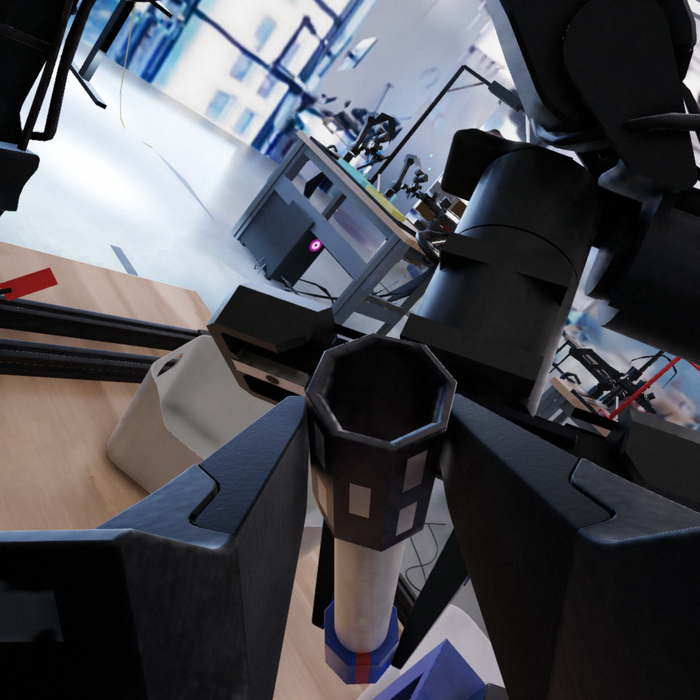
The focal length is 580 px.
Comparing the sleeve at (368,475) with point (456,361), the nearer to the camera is the sleeve at (368,475).
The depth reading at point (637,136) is 21.0 centimetres.
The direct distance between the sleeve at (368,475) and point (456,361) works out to 11.9 centimetres.
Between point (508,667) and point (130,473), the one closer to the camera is point (508,667).
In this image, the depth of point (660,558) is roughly 4.4 centimetres.
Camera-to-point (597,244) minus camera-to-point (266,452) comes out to 19.6 centimetres.
